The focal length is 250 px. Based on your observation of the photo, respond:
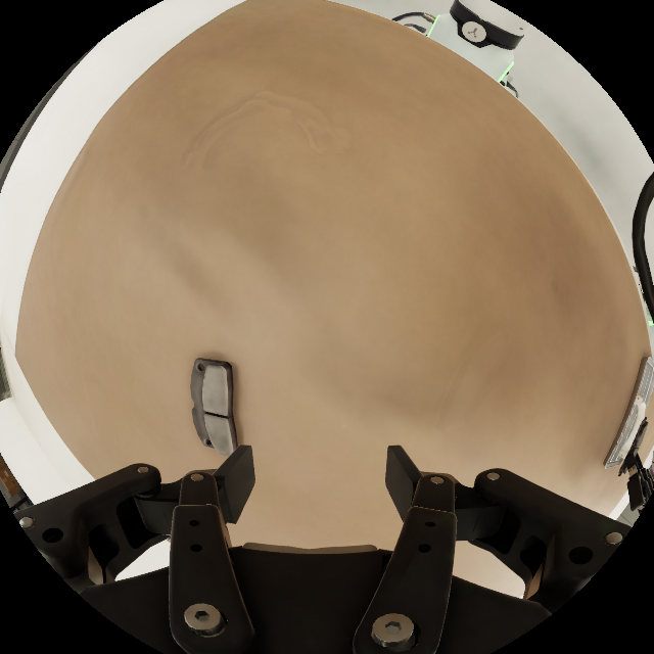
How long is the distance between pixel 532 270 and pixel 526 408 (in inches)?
5.77

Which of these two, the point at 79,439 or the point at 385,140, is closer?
the point at 385,140

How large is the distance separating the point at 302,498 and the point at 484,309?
25.2 centimetres

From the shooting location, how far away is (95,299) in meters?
0.192

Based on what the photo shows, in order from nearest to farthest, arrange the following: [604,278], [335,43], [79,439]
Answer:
[335,43], [604,278], [79,439]

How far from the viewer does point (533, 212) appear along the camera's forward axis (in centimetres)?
18.0

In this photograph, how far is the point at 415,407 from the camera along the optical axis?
7.96 inches

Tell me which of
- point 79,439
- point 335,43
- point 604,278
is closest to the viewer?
point 335,43

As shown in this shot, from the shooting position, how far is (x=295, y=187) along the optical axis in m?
0.182

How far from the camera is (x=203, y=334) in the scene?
0.642 ft

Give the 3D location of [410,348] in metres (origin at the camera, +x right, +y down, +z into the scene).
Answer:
(0.068, 0.018, 0.196)

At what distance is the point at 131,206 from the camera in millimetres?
181

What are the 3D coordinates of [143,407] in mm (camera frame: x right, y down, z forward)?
(-191, 84, 205)

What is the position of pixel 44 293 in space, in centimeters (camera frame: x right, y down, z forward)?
(-40.1, -4.7, 19.0)

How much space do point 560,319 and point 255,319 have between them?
31.3cm

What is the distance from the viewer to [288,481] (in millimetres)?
212

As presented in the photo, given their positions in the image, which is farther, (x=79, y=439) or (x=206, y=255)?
(x=79, y=439)

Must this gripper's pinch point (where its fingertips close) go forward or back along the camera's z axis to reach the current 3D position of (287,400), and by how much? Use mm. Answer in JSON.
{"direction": "forward", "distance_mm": 89}

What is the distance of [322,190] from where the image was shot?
0.597 feet

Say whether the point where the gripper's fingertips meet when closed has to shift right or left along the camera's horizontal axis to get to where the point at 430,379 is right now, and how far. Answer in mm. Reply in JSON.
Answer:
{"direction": "right", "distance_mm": 92}

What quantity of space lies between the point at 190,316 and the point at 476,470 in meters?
0.328

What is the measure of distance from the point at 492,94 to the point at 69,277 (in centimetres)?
56.1

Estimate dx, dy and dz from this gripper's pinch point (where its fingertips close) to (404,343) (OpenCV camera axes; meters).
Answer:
(0.065, -0.054, 0.083)

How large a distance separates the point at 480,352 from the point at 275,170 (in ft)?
0.782

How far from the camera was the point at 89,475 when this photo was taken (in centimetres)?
22.1

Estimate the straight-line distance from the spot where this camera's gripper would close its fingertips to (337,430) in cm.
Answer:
9.6
